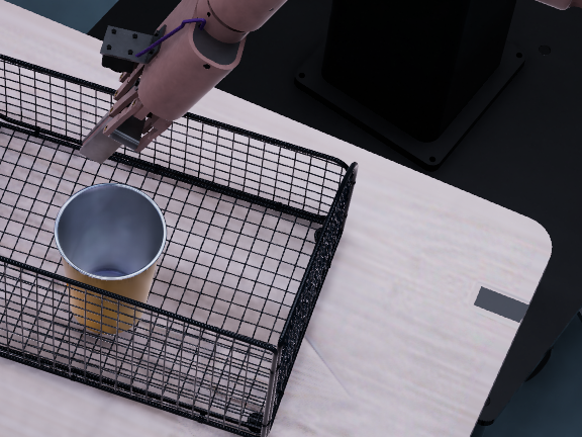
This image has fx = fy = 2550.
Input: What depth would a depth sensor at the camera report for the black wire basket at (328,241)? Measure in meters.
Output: 2.00 m
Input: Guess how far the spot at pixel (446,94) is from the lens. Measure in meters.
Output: 2.46 m
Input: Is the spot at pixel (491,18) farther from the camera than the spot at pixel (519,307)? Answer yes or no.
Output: yes
